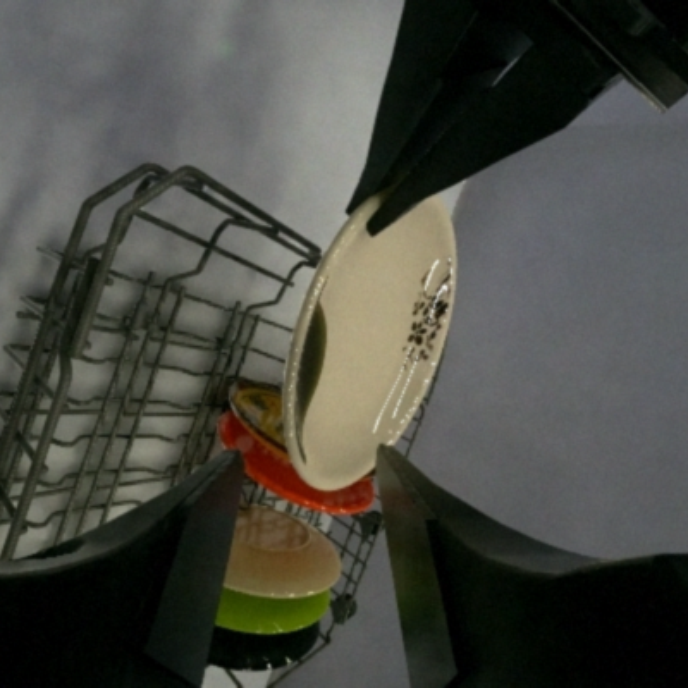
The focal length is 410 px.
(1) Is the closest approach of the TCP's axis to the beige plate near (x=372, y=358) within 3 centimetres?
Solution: no
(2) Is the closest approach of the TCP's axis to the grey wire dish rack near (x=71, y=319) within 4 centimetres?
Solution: no
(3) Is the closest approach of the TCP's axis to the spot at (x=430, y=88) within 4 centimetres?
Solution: no
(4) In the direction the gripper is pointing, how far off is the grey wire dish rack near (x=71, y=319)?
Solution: Looks like 6.0 centimetres.
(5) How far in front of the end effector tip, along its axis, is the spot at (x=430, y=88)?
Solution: Close to 6.3 centimetres.
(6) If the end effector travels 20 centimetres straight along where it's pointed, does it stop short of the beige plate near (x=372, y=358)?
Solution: no
